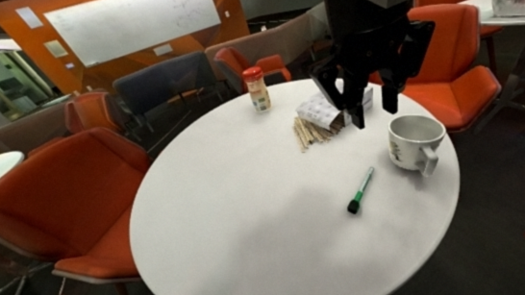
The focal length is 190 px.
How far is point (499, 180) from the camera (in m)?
1.060
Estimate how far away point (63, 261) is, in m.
0.637
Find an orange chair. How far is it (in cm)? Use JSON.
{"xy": [45, 197], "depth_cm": 78.8}
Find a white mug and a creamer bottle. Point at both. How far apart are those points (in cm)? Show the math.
White mug: pixel (415, 154), depth ≈ 38.1 cm
Creamer bottle: pixel (263, 98), depth ≈ 76.9 cm
Difference in the image plane ≈ 35.9 cm
Depth difference = 76.9 - 38.1 = 38.8 cm
Distance = sqrt(difference in the image plane^2 + depth difference^2) = sqrt(35.9^2 + 38.8^2) = 52.9 cm
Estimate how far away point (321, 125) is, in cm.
56.6
